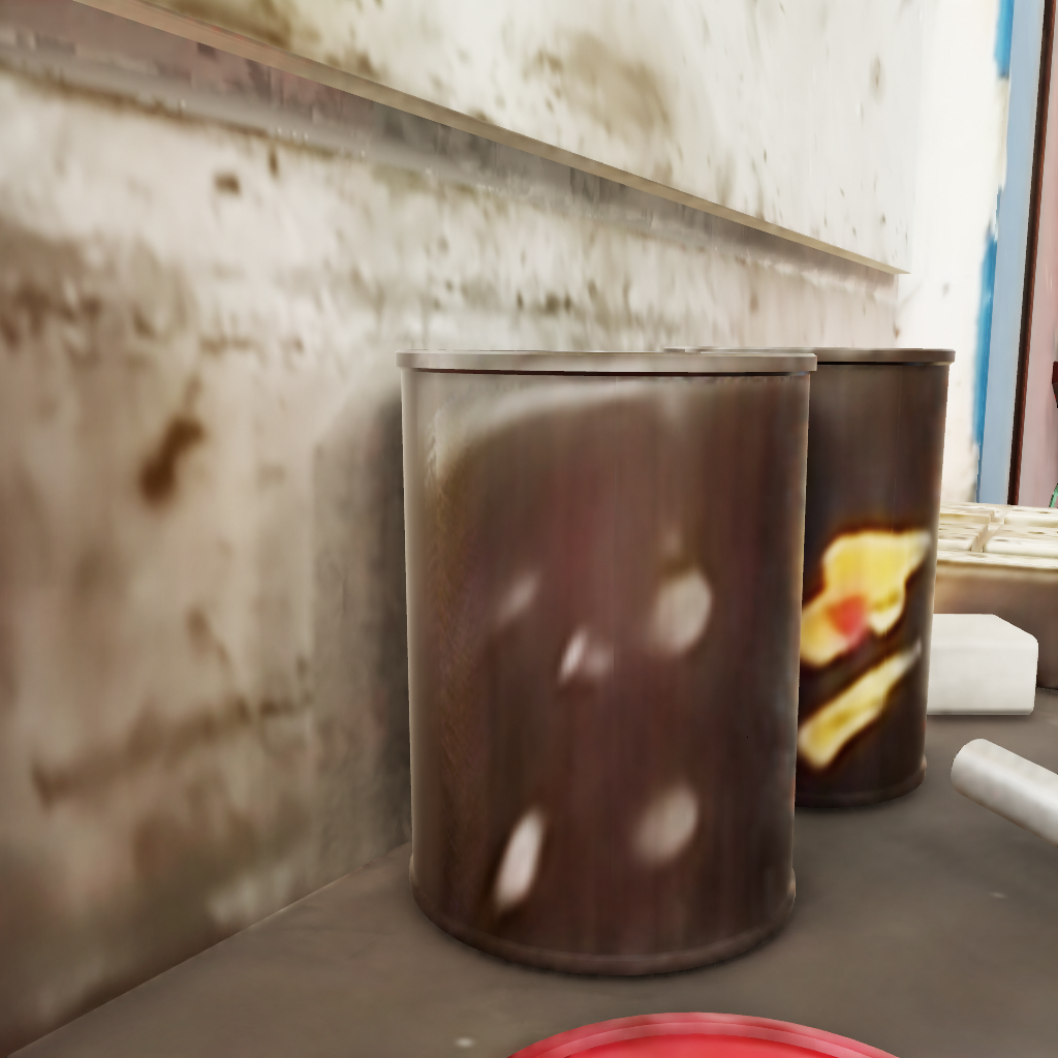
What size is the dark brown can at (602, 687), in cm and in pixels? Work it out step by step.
Physical size ≈ 14.1 cm
Edges: (600, 975), (606, 351)
Apparent size = sqrt((606 - 600)^2 + (975 - 351)^2) = 624 px
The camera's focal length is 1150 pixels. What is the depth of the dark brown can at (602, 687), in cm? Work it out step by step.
Distance from the camera = focal length * physical size / apparent size = 1150 * 14.1 / 624 = 26.0 cm
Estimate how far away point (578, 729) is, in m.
0.253
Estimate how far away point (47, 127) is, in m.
0.221
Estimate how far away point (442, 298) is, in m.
0.331
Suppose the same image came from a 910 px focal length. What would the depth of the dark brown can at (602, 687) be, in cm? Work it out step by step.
Distance from the camera = focal length * physical size / apparent size = 910 * 14.1 / 624 = 20.6 cm
